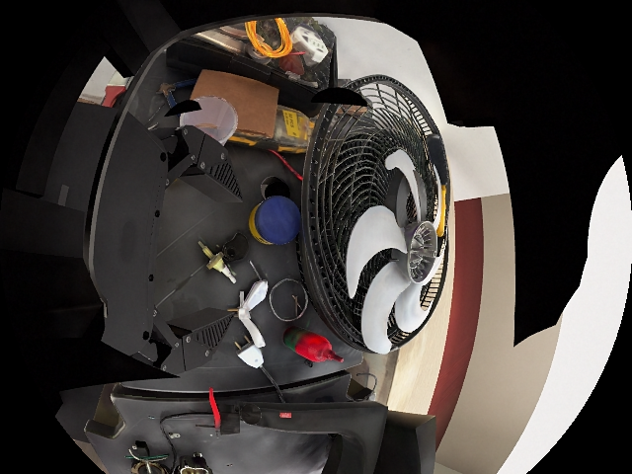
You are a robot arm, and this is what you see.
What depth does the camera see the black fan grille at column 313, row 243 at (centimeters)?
25.2 centimeters

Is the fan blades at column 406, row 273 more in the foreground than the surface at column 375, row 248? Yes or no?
No

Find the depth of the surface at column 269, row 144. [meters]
0.323 meters

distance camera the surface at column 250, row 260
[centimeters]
31.3 centimeters

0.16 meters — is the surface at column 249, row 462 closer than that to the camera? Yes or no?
No

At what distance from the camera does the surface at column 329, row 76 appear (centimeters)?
35.3 centimeters

